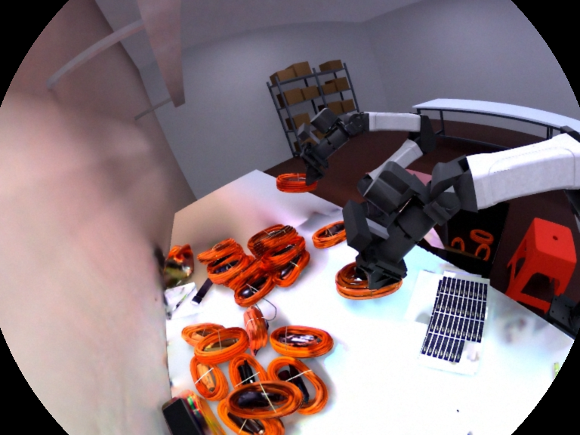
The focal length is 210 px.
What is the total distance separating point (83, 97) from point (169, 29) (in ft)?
1.87

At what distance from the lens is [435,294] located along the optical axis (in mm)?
412

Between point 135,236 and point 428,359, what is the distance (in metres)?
1.05

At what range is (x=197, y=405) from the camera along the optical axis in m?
0.29

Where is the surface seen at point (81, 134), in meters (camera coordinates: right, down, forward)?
(-0.822, -0.329, 0.506)

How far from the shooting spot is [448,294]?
384 mm

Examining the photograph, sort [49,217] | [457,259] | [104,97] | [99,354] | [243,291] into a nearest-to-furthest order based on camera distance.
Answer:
[99,354]
[49,217]
[243,291]
[457,259]
[104,97]

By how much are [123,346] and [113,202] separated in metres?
0.58

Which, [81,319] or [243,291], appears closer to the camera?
[81,319]

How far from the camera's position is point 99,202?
54.5cm

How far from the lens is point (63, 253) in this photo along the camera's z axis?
28.8 cm

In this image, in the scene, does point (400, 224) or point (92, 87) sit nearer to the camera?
point (400, 224)

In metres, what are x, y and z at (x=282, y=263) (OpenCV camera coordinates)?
(-0.023, 0.135, 0.613)

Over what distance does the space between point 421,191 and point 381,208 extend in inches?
2.66

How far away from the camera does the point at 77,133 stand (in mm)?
477

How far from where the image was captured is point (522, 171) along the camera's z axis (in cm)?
13.8

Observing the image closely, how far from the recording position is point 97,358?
235 mm
